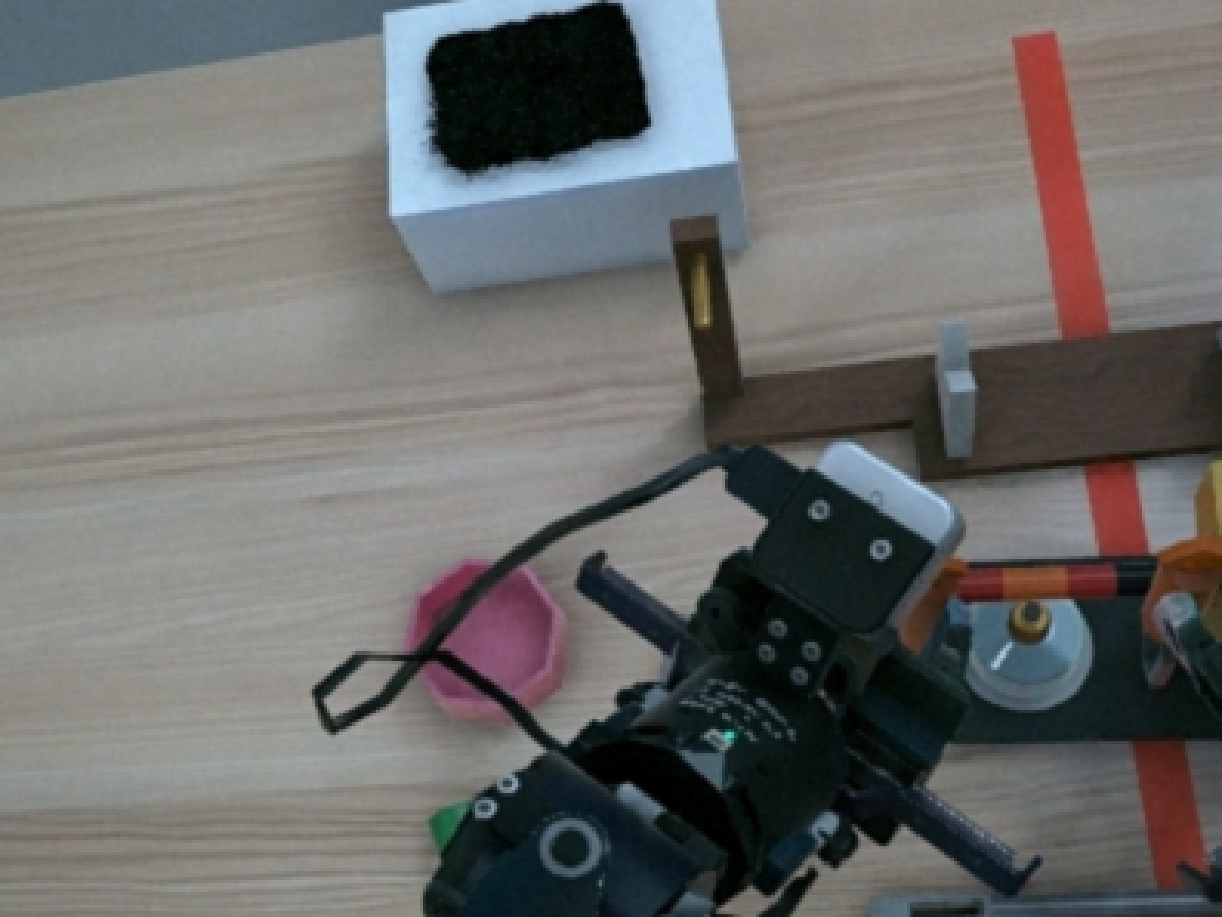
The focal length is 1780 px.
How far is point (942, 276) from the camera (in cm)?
80.4
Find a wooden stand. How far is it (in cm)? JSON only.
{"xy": [1001, 427], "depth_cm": 76.1}
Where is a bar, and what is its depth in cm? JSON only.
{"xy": [1167, 900], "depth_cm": 67.8}
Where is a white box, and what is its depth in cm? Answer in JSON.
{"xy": [516, 236], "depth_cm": 81.0}
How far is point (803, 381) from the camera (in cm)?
79.0
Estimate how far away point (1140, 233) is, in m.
0.789
